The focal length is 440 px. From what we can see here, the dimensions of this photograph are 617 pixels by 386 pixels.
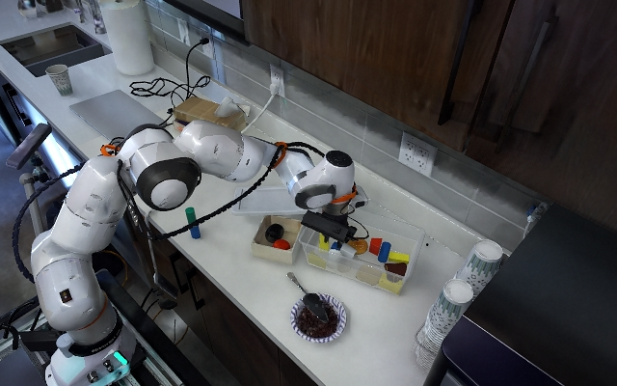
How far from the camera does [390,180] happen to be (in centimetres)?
145.7

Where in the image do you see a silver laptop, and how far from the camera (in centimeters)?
(104,115), 190.0 centimeters

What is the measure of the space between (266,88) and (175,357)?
3.317ft

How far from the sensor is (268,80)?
5.483 feet

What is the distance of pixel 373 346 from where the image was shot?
114.6 centimetres

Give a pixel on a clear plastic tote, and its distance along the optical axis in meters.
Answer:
(355, 269), 1.250 meters

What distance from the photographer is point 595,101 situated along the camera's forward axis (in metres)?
0.581

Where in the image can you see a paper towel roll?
(131, 38)

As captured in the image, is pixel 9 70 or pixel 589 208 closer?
pixel 589 208

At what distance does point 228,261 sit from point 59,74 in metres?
1.291

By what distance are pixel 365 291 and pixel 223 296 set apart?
0.448 m

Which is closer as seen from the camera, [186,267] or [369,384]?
[369,384]

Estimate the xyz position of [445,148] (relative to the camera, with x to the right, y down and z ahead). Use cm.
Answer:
(38.5, -12.6, 123.0)

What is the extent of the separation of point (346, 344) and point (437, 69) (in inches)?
29.23

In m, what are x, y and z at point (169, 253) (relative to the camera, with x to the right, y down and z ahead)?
(-0.506, 0.219, 1.595)

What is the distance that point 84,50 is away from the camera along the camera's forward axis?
2457 mm

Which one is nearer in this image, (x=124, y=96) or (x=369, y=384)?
(x=369, y=384)

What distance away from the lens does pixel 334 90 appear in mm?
1440

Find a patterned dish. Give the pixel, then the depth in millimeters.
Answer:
[336, 324], 1176 millimeters

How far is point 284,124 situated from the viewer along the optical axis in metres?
1.706

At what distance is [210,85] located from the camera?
1.970 meters
